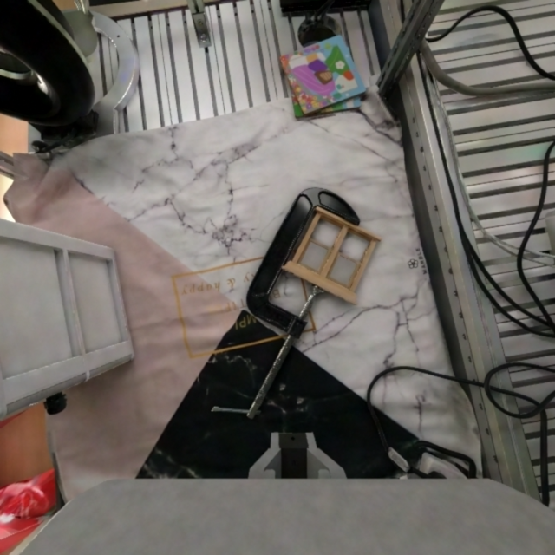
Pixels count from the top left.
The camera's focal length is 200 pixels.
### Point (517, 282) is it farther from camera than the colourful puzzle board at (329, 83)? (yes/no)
no

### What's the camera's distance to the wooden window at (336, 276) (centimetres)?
40.8 cm

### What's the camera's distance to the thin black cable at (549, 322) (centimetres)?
32.3 cm

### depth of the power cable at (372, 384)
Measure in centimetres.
39.7 cm

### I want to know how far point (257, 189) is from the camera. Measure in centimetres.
43.3 cm

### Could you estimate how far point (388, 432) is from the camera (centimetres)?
39.4 cm

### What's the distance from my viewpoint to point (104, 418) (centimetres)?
40.1 cm

